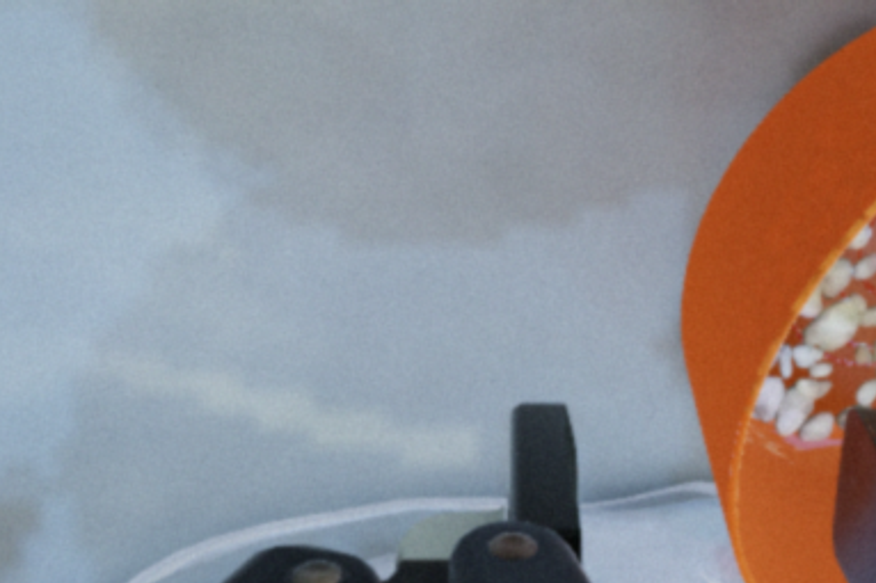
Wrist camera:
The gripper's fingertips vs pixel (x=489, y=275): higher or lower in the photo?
In the photo, the gripper's fingertips appear lower than pixel (x=489, y=275).
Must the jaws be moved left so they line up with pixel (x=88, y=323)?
yep
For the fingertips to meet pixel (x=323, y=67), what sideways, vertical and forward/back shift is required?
Pixel (x=323, y=67) is 5.1 cm left, 4.9 cm up and 3.1 cm forward.
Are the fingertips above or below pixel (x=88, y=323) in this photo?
The fingertips appear below pixel (x=88, y=323) in the photo.
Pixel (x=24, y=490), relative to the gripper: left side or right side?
Going by the photo, left.
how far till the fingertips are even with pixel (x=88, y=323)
About 3.1 cm, forward only.
